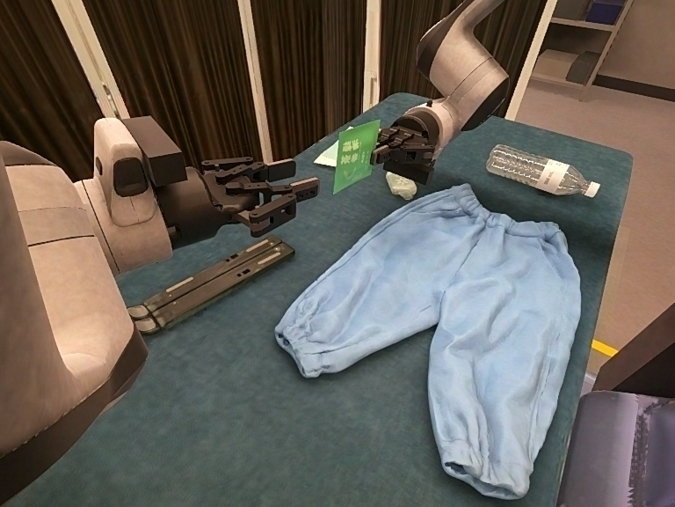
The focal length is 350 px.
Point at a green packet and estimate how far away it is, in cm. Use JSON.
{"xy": [357, 149], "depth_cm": 46.5}
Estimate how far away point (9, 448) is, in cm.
7.5
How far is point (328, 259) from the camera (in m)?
0.638
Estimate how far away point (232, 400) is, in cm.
46.0
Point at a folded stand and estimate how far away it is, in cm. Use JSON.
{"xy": [272, 249], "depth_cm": 63.1}
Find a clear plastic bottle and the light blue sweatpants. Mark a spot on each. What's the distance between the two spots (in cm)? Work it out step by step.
Clear plastic bottle: pixel (560, 177), depth ~ 73.9 cm
Light blue sweatpants: pixel (445, 268), depth ~ 59.8 cm
Offset in the image plane ~ 33.9 cm
Depth offset = 73.9 - 59.8 = 14.1 cm
Total distance = sqrt(offset in the image plane**2 + depth offset**2) = sqrt(33.9**2 + 14.1**2) = 36.7 cm
